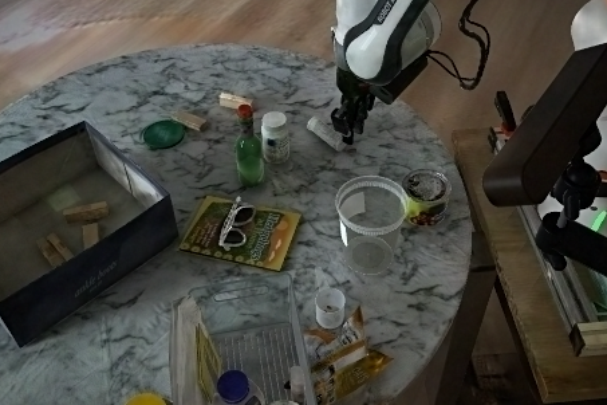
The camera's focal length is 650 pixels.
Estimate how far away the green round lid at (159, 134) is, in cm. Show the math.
Physical span ≈ 8.5 cm
Endpoints: (143, 134), (184, 134)
Span in the image = 184 - 143 = 41 px
Distance from the camera = focal length · physical span / span in the image = 650 · 8.5 / 41 = 134.8 cm
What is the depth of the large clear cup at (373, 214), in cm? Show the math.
Physical span ≈ 16.6 cm
Endpoints: (373, 176), (373, 274)
Span in the image = 274 - 176 = 98 px
Distance from the camera = focal length · physical span / span in the image = 650 · 16.6 / 98 = 110.1 cm
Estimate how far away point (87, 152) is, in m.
1.257
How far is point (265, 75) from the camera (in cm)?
150.1
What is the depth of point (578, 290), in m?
1.059
